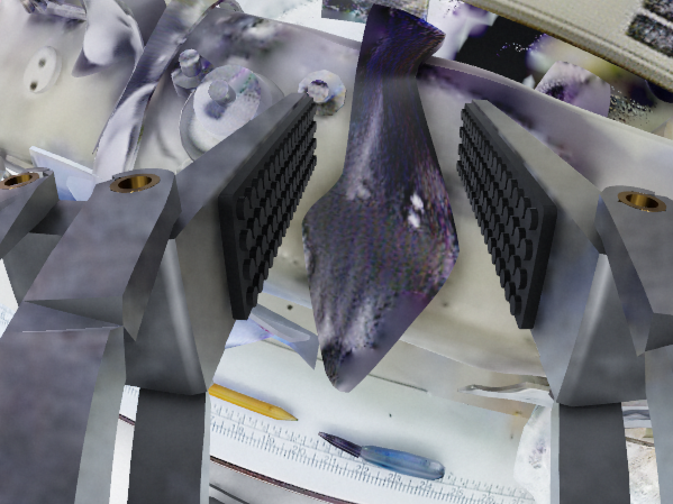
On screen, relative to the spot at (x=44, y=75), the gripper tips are lower.
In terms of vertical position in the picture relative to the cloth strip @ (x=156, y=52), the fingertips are further down.
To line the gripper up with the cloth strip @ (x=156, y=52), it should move 7.4 cm to the left and 2.5 cm up.
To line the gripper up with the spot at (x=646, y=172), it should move 8.5 cm to the right and 1.3 cm down.
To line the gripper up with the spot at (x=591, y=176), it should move 6.4 cm to the right and 1.4 cm down.
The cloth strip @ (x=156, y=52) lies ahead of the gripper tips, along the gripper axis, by 1.7 cm.
